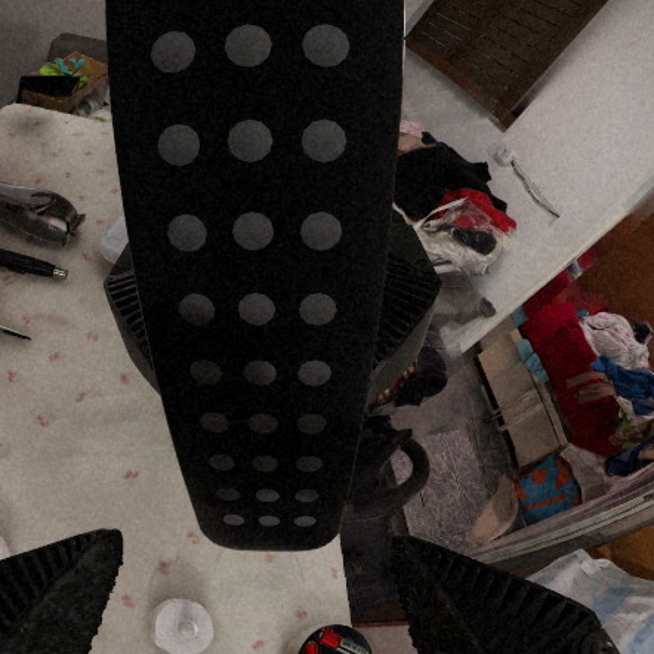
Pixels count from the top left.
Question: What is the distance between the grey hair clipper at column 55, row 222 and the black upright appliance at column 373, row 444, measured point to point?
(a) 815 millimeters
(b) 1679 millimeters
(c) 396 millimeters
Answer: (a) 815 millimeters

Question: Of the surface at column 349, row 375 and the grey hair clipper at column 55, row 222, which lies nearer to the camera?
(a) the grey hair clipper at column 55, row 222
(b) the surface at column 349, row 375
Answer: (b) the surface at column 349, row 375

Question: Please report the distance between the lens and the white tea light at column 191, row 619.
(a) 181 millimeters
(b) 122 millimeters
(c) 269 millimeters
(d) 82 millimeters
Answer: (a) 181 millimeters

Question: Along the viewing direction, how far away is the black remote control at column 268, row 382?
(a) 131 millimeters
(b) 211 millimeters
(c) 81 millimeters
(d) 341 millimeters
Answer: (c) 81 millimeters

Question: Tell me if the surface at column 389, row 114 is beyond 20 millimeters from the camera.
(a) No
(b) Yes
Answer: (b) Yes

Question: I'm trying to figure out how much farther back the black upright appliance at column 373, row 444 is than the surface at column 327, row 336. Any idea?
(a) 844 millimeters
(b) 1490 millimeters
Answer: (a) 844 millimeters

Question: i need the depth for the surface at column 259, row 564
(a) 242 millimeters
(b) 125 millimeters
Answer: (a) 242 millimeters

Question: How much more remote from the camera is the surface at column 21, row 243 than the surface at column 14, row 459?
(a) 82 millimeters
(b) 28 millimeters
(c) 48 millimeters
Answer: (a) 82 millimeters

